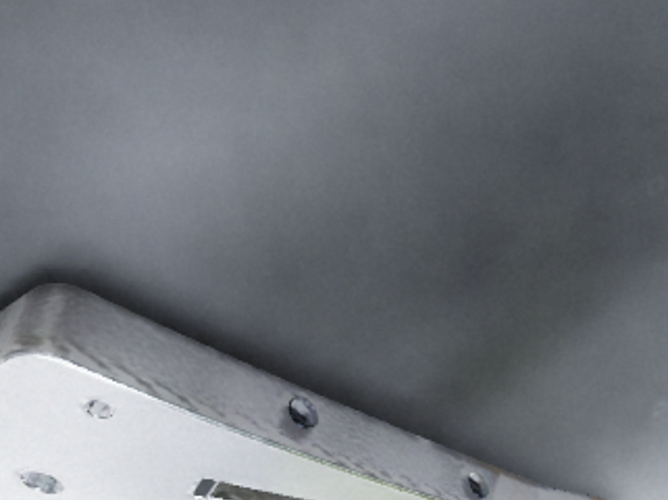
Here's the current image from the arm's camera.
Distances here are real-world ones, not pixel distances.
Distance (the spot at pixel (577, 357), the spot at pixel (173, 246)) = 10.5 centimetres.
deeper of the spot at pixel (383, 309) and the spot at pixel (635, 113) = The spot at pixel (383, 309).
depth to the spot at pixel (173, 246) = 12.0 centimetres.
